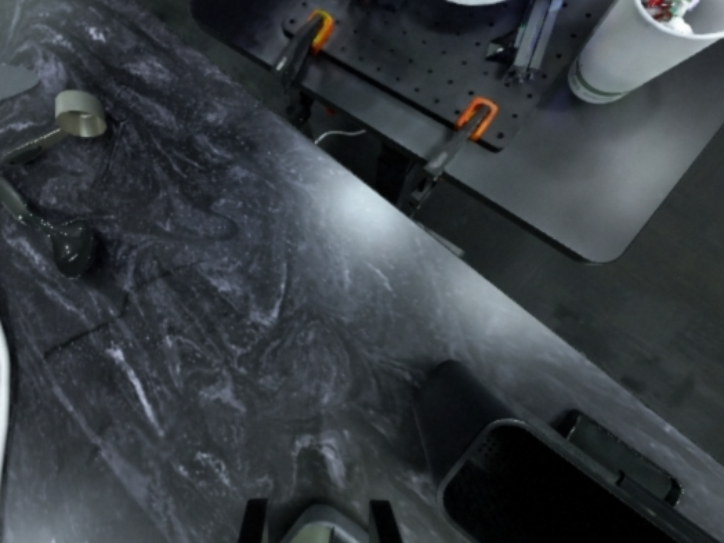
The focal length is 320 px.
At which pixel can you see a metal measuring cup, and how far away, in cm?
(80,122), 27.4 cm

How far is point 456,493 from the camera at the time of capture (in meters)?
0.200

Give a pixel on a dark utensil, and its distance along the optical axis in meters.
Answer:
[78, 246], 0.276 meters

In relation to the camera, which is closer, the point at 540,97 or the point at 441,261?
the point at 441,261

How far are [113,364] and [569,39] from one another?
1.878 feet

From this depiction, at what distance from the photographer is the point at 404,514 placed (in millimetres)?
279

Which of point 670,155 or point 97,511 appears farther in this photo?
point 670,155

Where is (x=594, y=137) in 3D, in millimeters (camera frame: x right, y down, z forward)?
(229, -143, 377)

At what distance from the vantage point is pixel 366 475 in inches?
10.97

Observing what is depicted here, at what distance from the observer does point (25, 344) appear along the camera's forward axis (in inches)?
10.80

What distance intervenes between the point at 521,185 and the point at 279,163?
25.8cm

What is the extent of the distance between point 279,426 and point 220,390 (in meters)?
0.063

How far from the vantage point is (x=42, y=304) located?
0.276m

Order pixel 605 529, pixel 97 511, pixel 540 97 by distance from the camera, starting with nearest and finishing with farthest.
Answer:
pixel 605 529, pixel 97 511, pixel 540 97

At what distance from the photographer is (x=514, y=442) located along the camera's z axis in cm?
27.7

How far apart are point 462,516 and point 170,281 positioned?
280 mm

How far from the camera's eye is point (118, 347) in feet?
0.907

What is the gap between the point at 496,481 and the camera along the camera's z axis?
269 millimetres

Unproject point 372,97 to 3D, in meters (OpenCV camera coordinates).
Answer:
(0.003, -0.211, 0.375)

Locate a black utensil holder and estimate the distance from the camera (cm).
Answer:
(492,477), 26.9 cm
